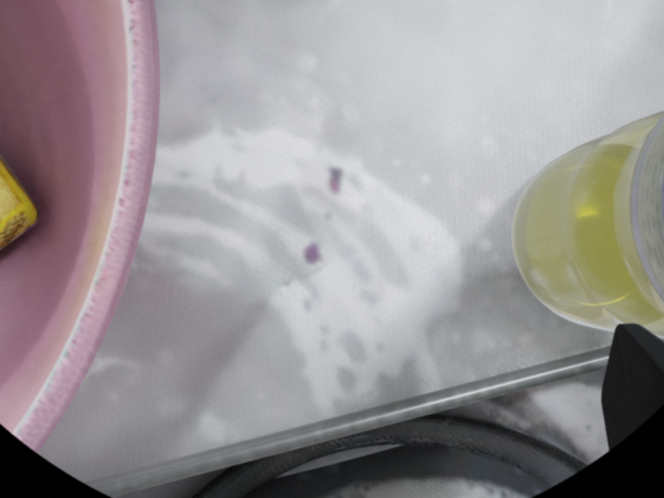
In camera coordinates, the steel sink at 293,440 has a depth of 35.3 centimeters.
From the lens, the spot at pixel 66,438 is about 34.7 centimeters away.
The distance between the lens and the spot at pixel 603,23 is 36.8 centimeters.
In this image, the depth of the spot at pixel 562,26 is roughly 36.7 centimeters.
